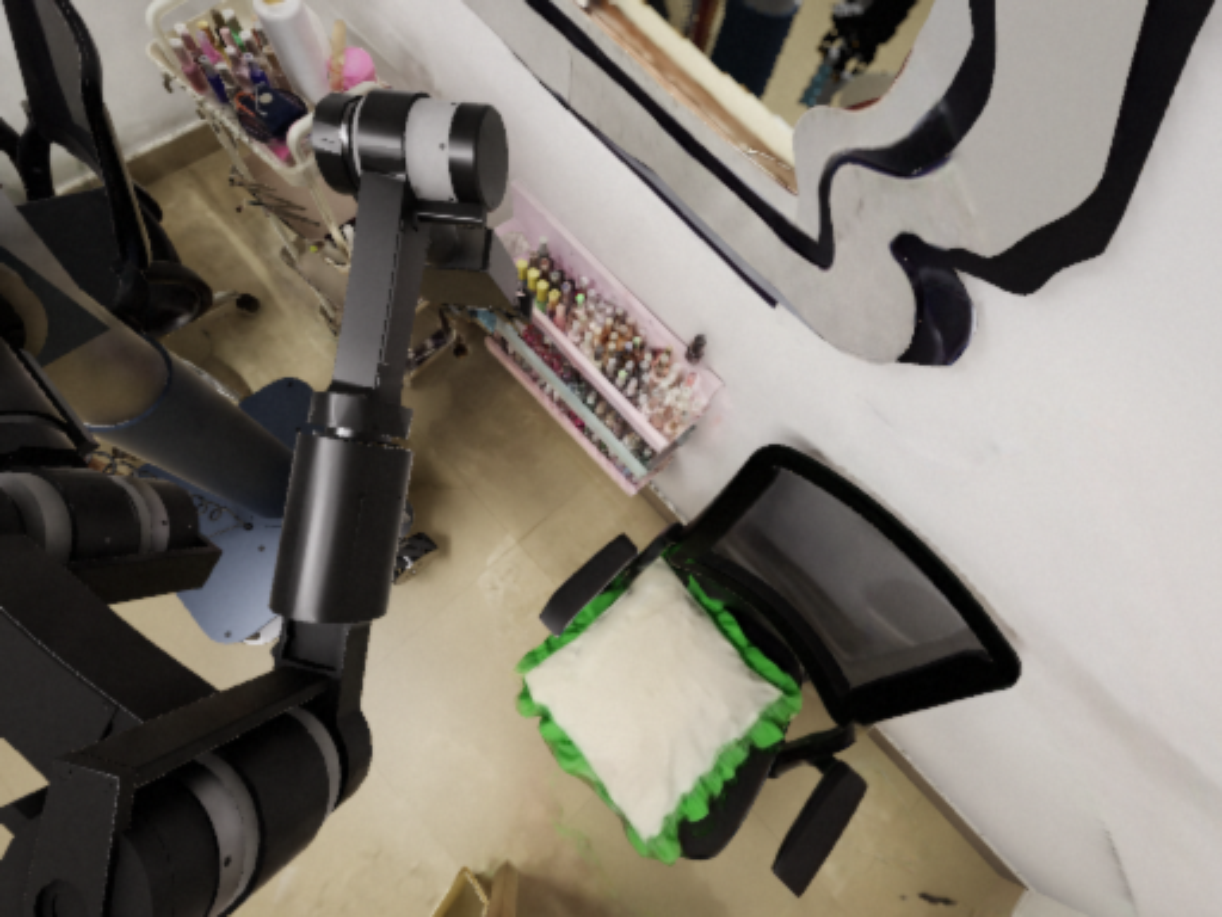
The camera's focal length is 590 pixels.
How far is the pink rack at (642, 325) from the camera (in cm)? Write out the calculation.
Physical size ≈ 54.7 cm
Edge pixels: (513, 195), (713, 396)
Size in pixels = √((713 - 513)² + (396 - 195)²) = 284 px
Distance from the camera = focal length × physical size / size in pixels = 590 × 54.7 / 284 = 113.6 cm
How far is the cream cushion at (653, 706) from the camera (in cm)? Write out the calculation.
Physical size ≈ 43.0 cm
Edge pixels: (580, 778), (736, 625)
Size in pixels = √((736 - 580)² + (778 - 625)²) = 219 px
Distance from the camera = focal length × physical size / size in pixels = 590 × 43.0 / 219 = 115.8 cm
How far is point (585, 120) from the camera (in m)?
0.80
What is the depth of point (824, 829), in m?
0.98
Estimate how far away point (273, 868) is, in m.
0.28
